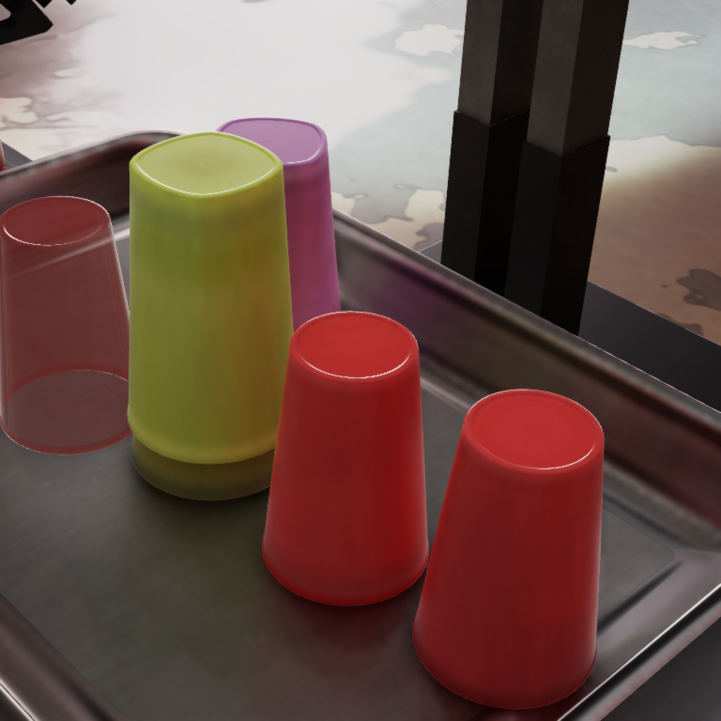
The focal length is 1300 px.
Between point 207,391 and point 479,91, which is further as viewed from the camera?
point 479,91

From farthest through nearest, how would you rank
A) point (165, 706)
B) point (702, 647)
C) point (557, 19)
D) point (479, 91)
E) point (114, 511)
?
1. point (479, 91)
2. point (557, 19)
3. point (114, 511)
4. point (702, 647)
5. point (165, 706)

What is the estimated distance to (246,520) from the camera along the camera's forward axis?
0.584 meters

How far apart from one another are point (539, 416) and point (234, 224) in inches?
5.82

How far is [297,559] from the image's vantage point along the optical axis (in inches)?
21.22

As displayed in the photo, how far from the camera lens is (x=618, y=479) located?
0.620 metres

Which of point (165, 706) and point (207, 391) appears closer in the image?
point (165, 706)

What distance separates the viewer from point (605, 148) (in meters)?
1.332

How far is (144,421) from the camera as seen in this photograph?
58.6 cm

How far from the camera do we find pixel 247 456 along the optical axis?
58.4 cm

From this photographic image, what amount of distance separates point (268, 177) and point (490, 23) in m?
0.814

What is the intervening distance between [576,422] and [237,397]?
162 mm

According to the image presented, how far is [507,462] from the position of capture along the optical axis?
45.4cm

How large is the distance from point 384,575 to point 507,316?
176mm

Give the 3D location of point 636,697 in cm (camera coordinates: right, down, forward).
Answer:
(10.9, 13.2, 51.1)

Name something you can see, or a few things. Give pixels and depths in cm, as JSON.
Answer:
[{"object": "yellow cup", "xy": [222, 339], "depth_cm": 55.1}]

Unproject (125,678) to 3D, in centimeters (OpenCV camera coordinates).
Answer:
(-9.1, 12.4, 50.6)

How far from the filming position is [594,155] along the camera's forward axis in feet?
4.341
